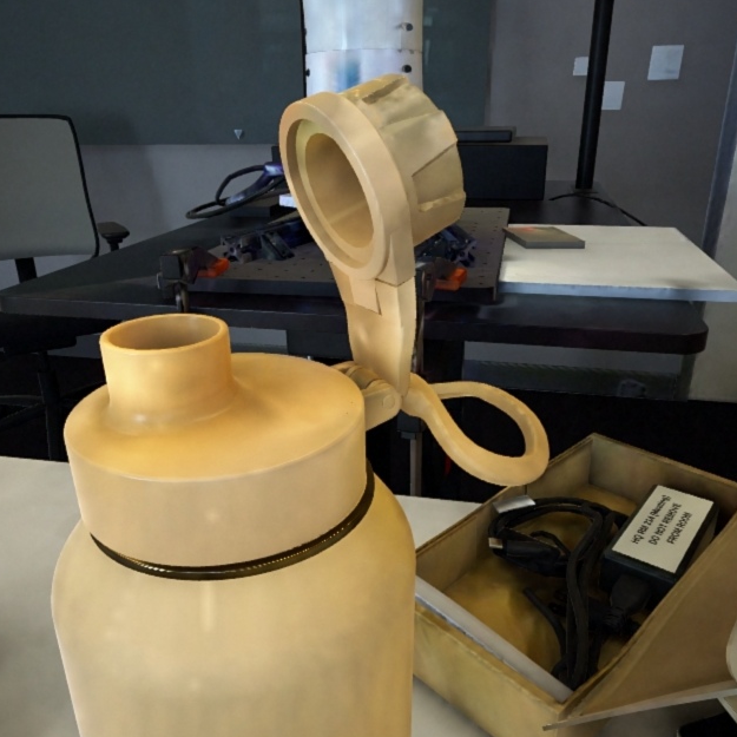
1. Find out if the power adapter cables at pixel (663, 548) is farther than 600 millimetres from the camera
no
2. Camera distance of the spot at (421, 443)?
537 millimetres
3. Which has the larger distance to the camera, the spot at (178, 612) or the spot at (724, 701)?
the spot at (724, 701)
